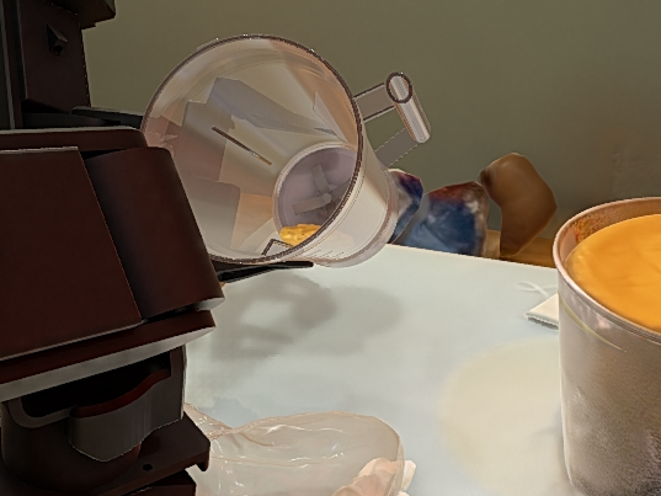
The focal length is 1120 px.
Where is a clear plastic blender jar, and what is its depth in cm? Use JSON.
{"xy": [255, 123], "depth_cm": 74.7}
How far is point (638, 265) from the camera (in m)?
0.674
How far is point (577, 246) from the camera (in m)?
0.701
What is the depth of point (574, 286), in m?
0.632
